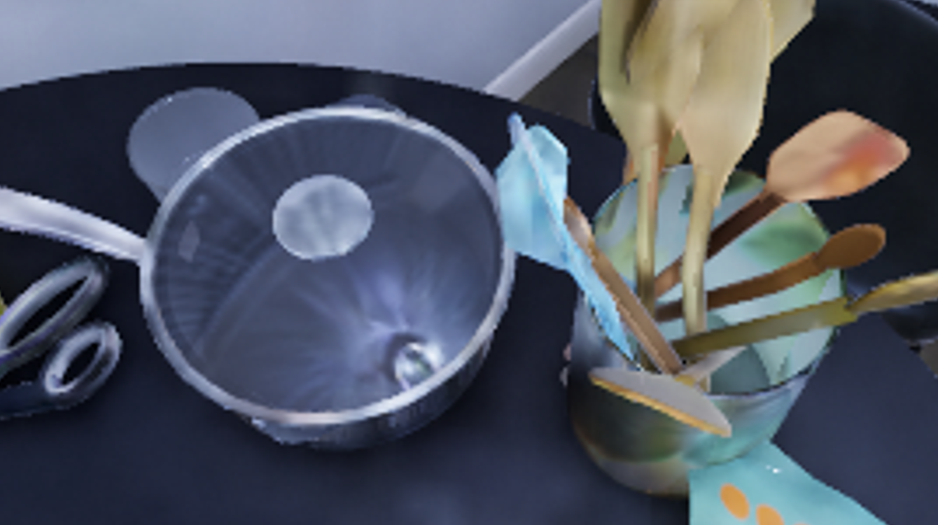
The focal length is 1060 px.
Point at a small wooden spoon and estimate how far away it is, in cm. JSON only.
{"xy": [862, 236], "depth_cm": 50.6}
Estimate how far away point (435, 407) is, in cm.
61.4
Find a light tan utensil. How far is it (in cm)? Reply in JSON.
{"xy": [663, 106], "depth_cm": 52.5}
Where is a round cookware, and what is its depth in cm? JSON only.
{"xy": [337, 306], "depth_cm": 55.8}
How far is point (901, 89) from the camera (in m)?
1.161
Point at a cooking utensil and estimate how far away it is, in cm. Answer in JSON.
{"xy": [869, 148], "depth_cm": 51.4}
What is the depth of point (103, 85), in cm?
74.2
